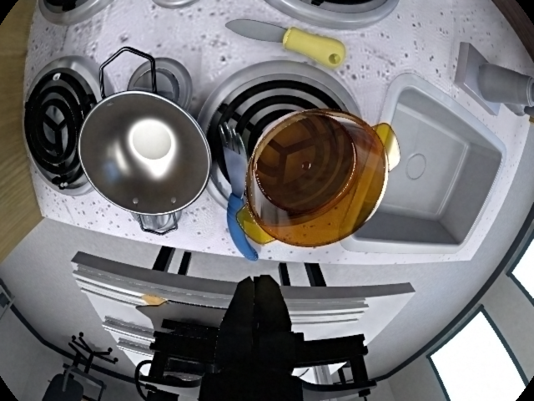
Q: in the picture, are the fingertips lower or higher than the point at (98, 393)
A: Higher
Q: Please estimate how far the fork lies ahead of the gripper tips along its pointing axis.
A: About 5.1 cm
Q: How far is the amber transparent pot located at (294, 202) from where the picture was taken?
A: About 16.5 cm
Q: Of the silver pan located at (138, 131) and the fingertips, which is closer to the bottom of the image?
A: The fingertips
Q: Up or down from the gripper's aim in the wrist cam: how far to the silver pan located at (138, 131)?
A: Up: 7.6 cm
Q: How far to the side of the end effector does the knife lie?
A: Right: 1.9 cm
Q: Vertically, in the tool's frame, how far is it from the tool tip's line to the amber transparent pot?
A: Up: 1.7 cm
